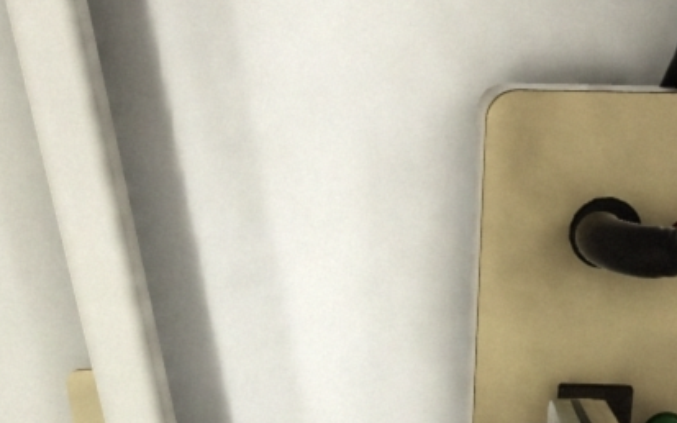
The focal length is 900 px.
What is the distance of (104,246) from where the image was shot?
18.2 cm

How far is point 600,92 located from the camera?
169mm

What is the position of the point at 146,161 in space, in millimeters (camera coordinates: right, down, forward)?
(-43, -11, 209)

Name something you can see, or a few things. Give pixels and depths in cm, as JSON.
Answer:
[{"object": "black cable", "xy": [600, 233], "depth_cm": 15.7}]

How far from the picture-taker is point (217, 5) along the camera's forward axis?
0.202 metres

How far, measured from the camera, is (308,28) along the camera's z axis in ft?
0.658

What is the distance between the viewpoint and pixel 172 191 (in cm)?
21.0

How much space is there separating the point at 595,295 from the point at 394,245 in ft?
0.165

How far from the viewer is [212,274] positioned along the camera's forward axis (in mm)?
213

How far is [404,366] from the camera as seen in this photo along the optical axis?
0.696 ft

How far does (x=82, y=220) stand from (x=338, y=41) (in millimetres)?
66

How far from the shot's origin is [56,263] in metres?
0.210

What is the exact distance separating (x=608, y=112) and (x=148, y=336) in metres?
0.102

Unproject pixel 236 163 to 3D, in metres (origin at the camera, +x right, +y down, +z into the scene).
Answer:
(-0.023, -0.010, 0.207)

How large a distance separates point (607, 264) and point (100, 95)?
0.102 meters
